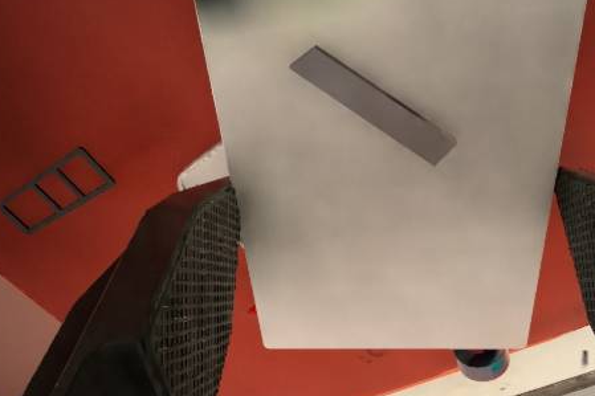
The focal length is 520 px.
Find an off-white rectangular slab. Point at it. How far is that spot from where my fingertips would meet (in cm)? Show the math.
Where the fingertips would meet: at (391, 179), depth ~ 10.8 cm
Off-white rectangular slab: at (353, 245), depth ~ 10.8 cm
Forward = object depth - fingertip depth = 10.8 - 10.8 = 0.0 cm
Right of the fingertips ~ -0.8 cm
Down from the fingertips ~ 1.4 cm
Total distance = sqrt(forward**2 + right**2 + down**2) = sqrt(0.0**2 + (-0.8)**2 + 1.4**2) = 1.6 cm
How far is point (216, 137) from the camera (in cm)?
14.2
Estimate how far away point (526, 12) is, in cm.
8.1
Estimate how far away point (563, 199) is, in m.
0.103
